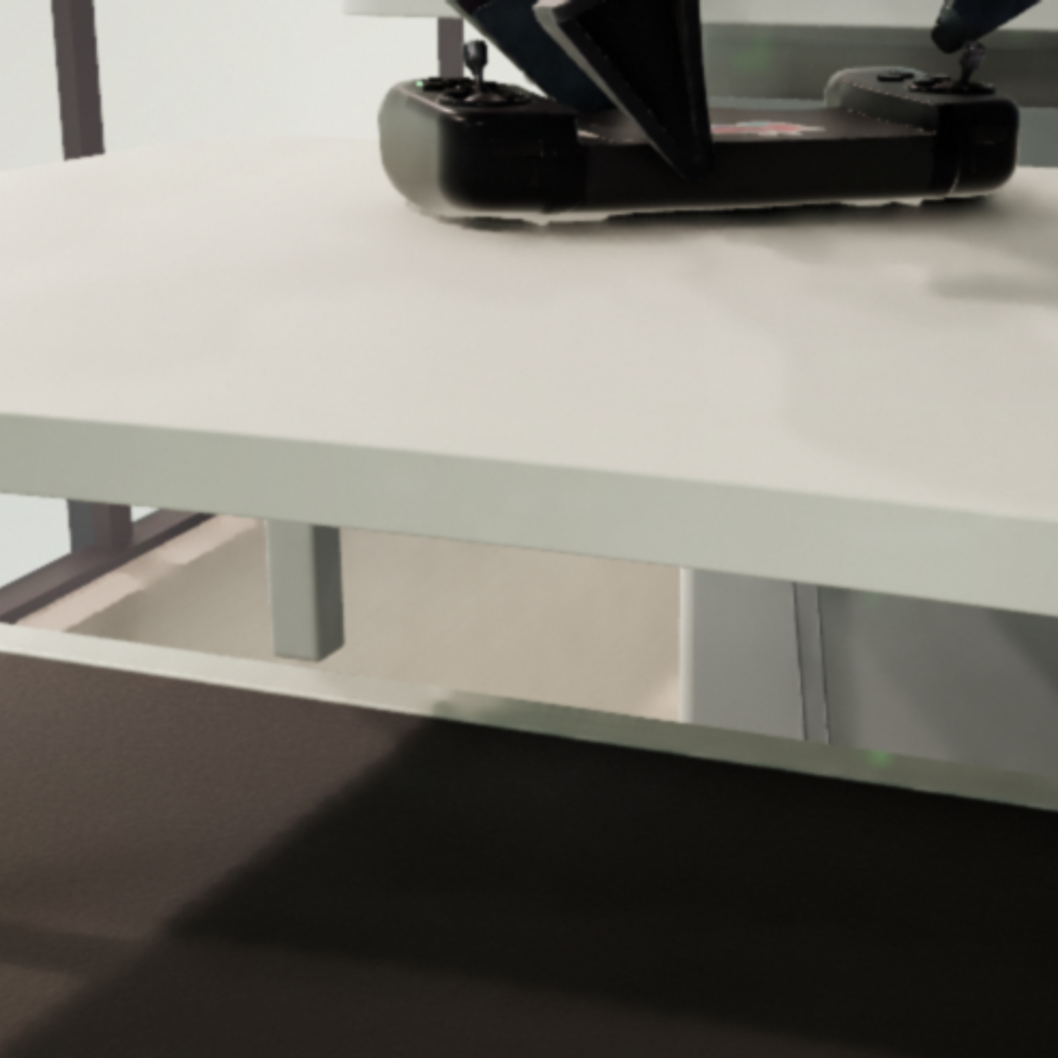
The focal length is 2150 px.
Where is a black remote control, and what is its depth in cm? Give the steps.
Pixel: (889, 151)
Edges: (378, 131), (1019, 134)
Apparent span = √((1019 - 378)² + (134 - 131)²) = 641 px
True span ≈ 22.2 cm
Distance from the camera = focal length × true span / apparent span = 2150 × 22.2 / 641 = 74.5 cm
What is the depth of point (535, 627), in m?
2.44
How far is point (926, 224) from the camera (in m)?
0.72
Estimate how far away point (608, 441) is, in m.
0.43
